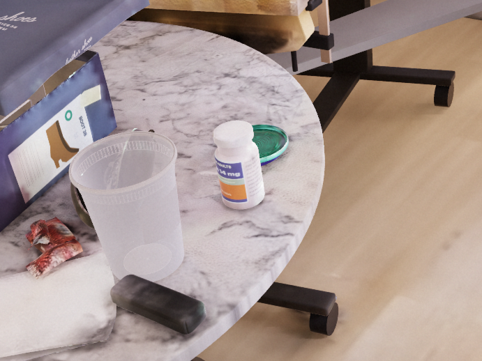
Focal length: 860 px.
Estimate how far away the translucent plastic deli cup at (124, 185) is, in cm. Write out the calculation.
Physical size ≈ 15.8 cm
Edge pixels: (120, 133), (131, 274)
Size in the image = sqrt((131 - 120)^2 + (274 - 133)^2) = 141 px
Distance = focal length * physical size / size in the image = 860 * 15.8 / 141 = 96.4 cm
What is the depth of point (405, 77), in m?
2.55
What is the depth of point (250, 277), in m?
0.95
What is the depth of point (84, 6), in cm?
110.3
